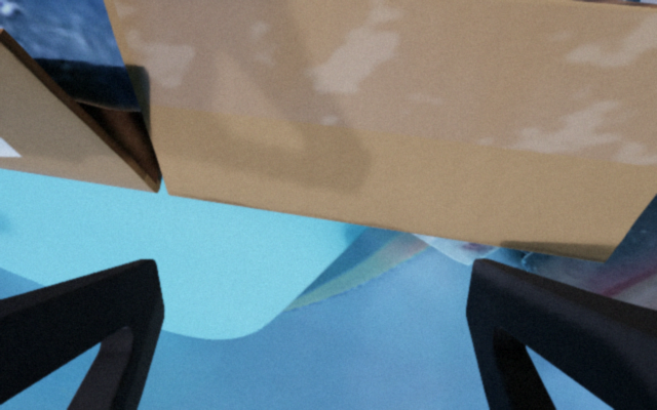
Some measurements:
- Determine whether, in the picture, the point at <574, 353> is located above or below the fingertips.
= below
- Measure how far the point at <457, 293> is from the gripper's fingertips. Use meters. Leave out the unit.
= 0.373
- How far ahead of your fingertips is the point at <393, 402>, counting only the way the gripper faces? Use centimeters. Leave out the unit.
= 17.4
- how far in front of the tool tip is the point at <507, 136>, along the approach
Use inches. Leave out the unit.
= 0.7
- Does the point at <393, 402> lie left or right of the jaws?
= right
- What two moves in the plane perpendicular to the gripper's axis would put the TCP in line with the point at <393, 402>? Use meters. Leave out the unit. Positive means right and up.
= [0.053, -0.225]
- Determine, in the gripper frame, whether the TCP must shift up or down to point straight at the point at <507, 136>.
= up
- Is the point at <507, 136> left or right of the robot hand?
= right
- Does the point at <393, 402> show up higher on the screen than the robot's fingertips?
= no
